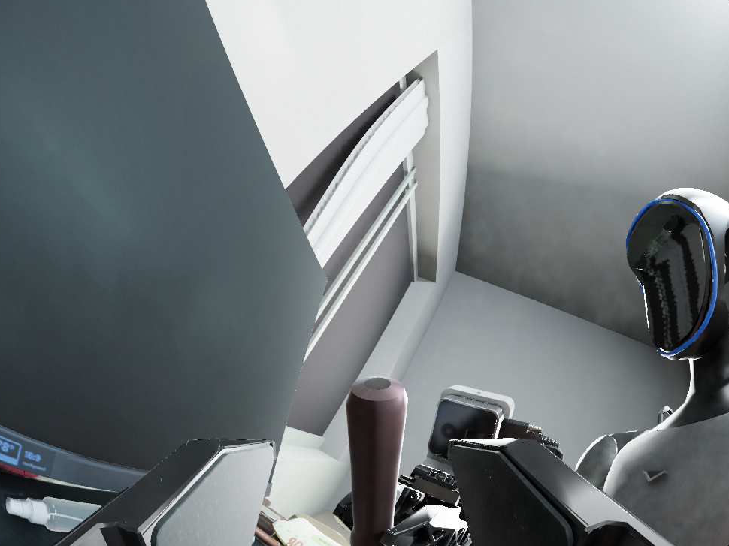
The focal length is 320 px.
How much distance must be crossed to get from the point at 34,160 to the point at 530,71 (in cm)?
177.3

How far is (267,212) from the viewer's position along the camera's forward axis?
0.317 metres

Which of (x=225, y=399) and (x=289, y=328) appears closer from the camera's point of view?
(x=225, y=399)

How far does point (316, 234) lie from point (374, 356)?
140.0 cm

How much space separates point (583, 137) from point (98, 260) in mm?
1915

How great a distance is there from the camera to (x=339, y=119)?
2.032 feet

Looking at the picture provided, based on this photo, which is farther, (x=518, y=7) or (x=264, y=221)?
(x=518, y=7)

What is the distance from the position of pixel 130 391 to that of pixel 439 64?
1260 millimetres

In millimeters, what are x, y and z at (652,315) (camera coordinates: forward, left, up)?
(186, -242, -36)

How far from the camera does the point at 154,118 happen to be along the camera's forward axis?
6.33 inches

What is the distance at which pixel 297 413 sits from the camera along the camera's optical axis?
1337 mm

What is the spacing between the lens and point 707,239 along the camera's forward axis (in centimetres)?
12.7

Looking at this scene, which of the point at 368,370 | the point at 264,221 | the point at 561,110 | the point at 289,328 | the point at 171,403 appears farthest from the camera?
the point at 368,370

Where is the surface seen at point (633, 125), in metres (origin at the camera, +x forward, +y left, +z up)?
(1.068, -1.366, 0.741)

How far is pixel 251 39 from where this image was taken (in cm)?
35.5

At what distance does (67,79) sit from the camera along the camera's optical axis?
91mm

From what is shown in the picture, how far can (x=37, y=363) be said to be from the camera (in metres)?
0.093
